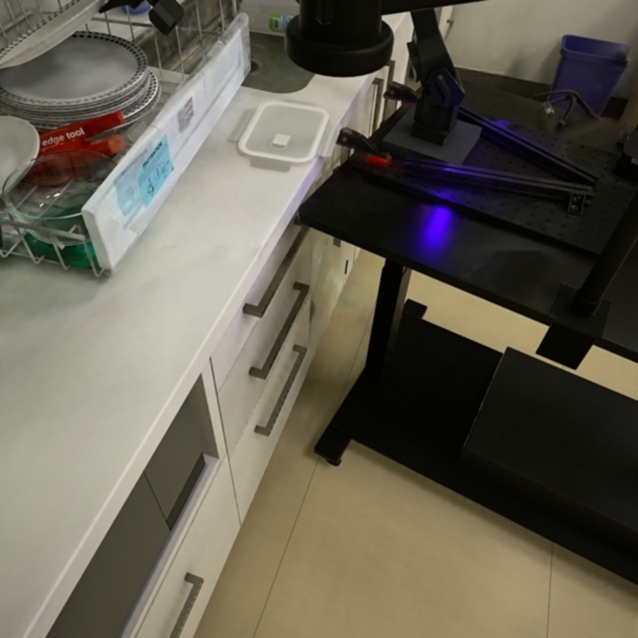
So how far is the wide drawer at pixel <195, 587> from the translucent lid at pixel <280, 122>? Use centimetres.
81.3 cm
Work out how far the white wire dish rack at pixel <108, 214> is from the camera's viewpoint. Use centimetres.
64.9 cm
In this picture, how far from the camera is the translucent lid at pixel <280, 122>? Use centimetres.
98.3 cm
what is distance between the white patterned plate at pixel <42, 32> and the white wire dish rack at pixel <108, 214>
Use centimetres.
55.4 cm
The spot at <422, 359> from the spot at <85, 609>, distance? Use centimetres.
113.6 cm
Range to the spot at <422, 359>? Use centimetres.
159.6 cm
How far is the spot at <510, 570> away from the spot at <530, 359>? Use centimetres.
53.0 cm
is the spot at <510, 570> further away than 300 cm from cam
no
